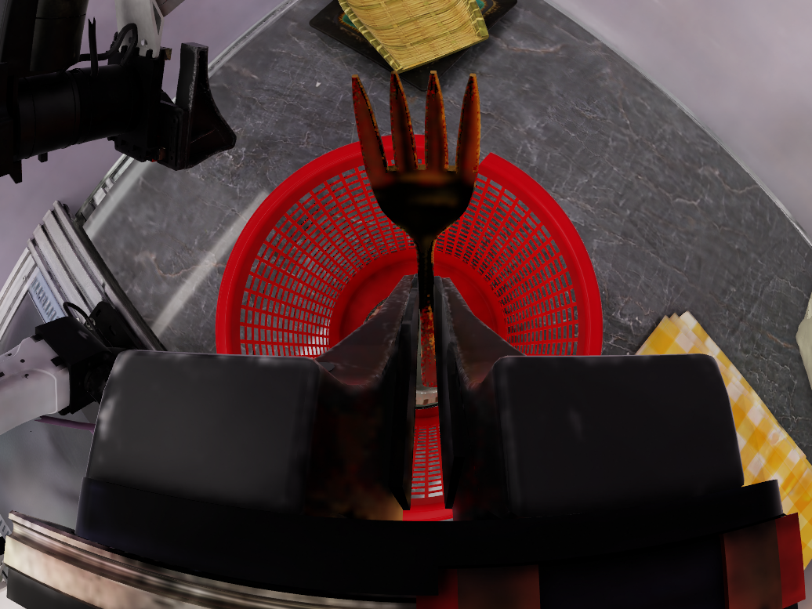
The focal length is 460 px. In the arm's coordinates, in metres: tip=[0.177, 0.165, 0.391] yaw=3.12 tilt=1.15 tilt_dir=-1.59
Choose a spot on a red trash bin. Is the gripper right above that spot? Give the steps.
Red trash bin: at (403, 262)
Spot straight below the gripper: (434, 331)
Gap right in the image ≈ -0.036 m
Gap up in the image ≈ 0.078 m
Image right, in the arm's axes = (cos(yaw), sin(yaw)) = (cos(3.12), sin(3.12)) = (-1.000, 0.022)
Image up, in the arm's axes = (-sin(yaw), cos(yaw)) = (-0.022, -1.000)
Move = gap right × image right + gap up × image up = -0.036 × (-1.000, 0.022) + 0.078 × (-0.022, -1.000) = (0.034, -0.079) m
Goal = tip + move = (0.177, 0.165) + (0.034, -0.079) = (0.211, 0.086) m
Length of the move = √(0.034² + (-0.079)²) = 0.086 m
Lined up (within 0.02 m)? 0.086 ≥ 0.02, so no
